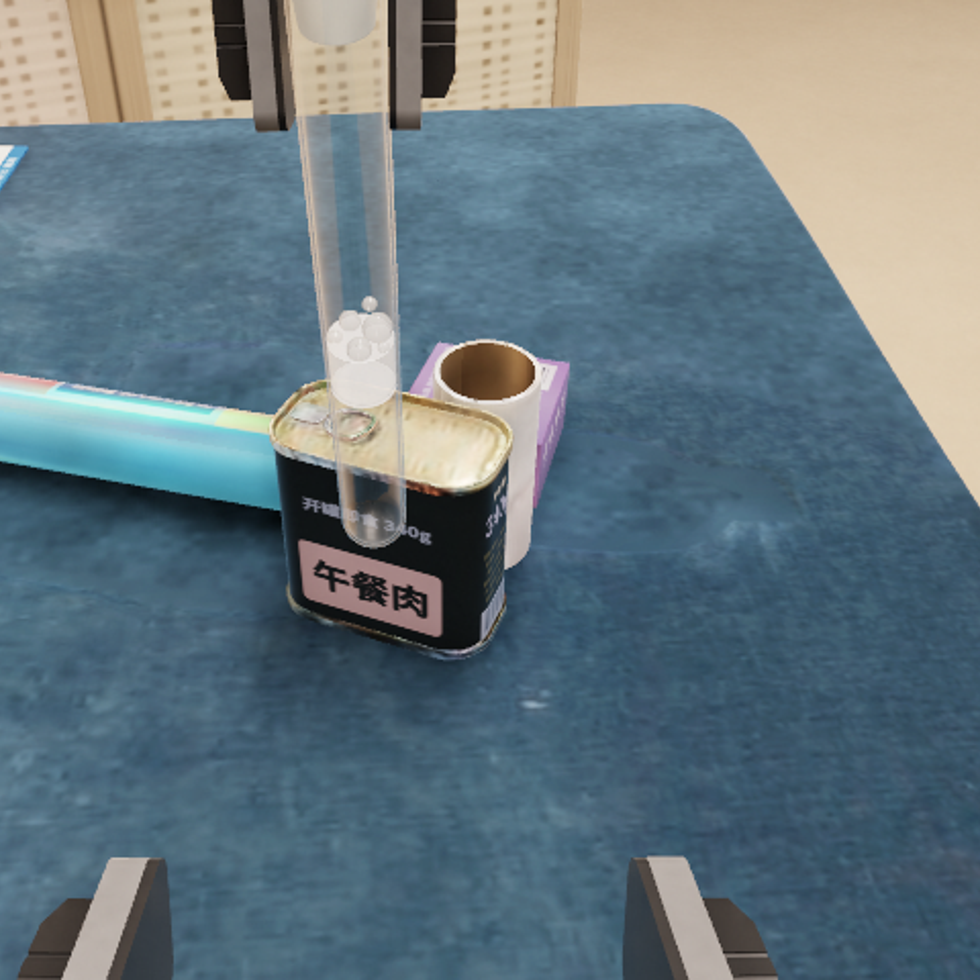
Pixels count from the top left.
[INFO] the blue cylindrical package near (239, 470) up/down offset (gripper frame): Down 61 millimeters.
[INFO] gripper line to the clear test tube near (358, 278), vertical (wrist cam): Up 63 millimeters.
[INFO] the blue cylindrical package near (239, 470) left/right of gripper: Left.
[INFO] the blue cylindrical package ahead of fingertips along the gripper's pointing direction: 403 millimeters.
